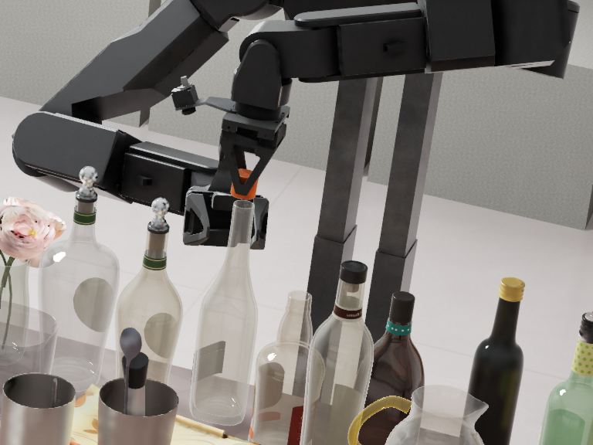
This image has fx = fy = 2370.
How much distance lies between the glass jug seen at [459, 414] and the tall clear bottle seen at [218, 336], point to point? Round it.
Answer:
1 foot
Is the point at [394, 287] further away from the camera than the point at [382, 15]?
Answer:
Yes
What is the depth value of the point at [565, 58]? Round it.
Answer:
10 feet
